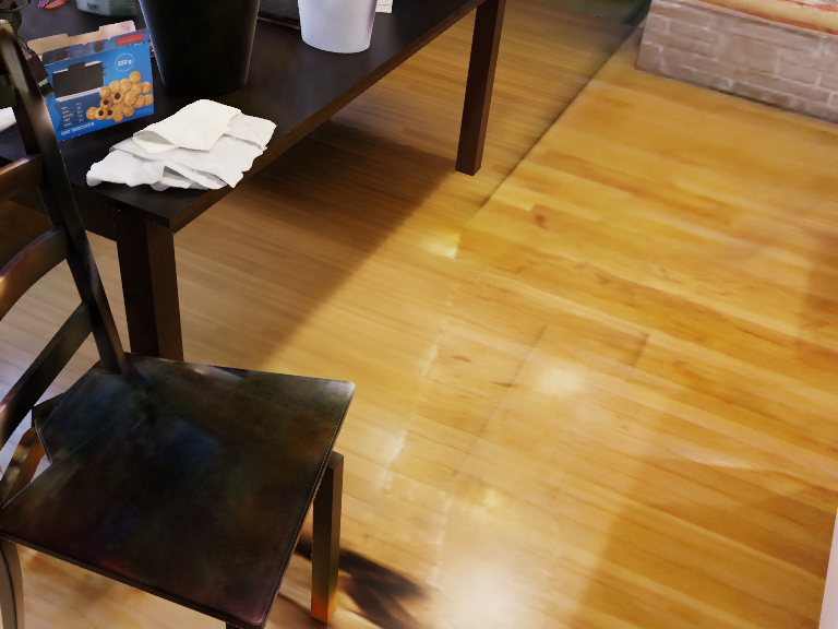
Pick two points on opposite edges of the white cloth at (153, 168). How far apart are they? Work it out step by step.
Real size ≈ 31.8 cm
Endpoints: (88, 183), (267, 143)
Size in the image = √((267 − 88)² + (183 − 143)²) = 183 px
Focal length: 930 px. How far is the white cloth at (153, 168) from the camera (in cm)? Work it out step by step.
Depth = focal length × real size / size in the image = 930 × 31.8 / 183 = 161.6 cm
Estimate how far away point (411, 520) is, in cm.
202.2
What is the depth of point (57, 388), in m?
2.23
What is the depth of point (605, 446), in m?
2.25
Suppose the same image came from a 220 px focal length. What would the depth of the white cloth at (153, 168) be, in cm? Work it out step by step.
Depth = focal length × real size / size in the image = 220 × 31.8 / 183 = 38.2 cm
